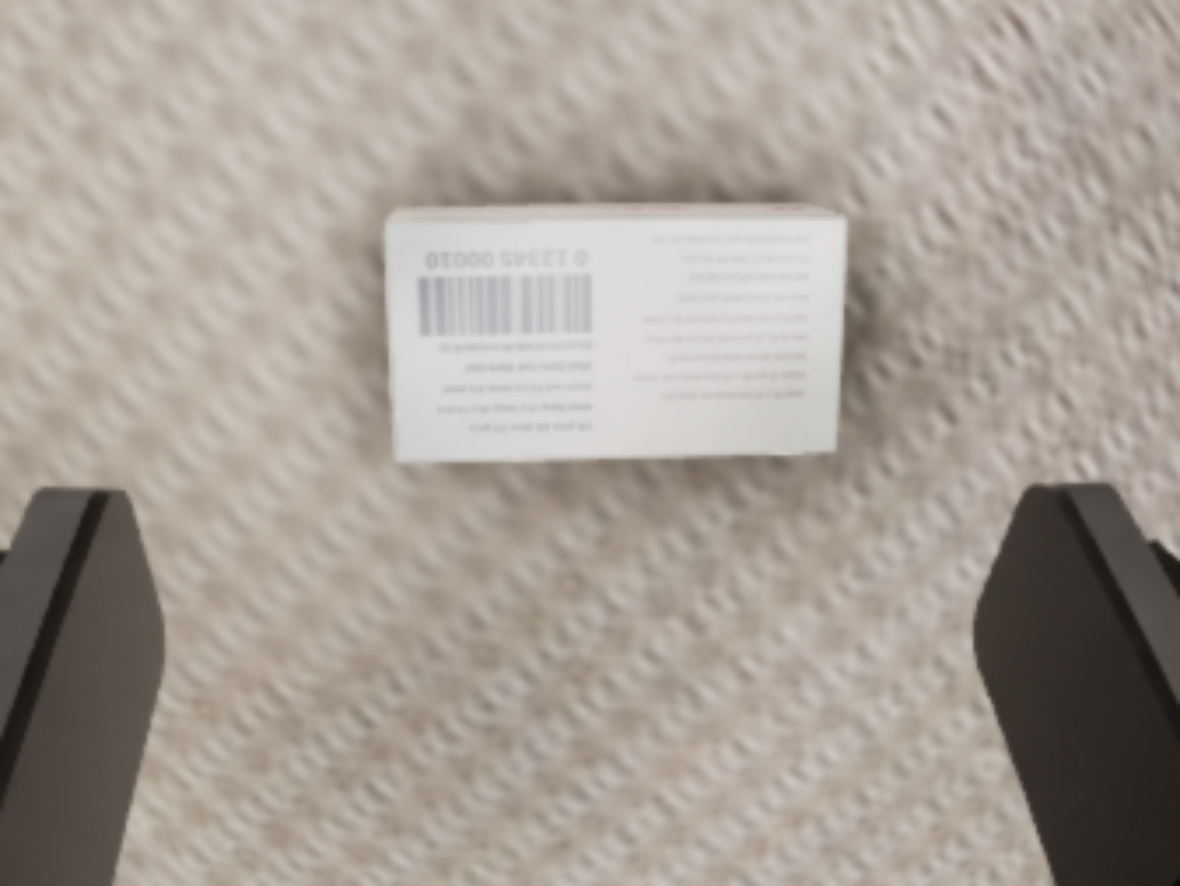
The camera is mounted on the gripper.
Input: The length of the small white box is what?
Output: 55 mm
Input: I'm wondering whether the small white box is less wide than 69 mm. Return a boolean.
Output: True
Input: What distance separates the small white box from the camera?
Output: 131 mm
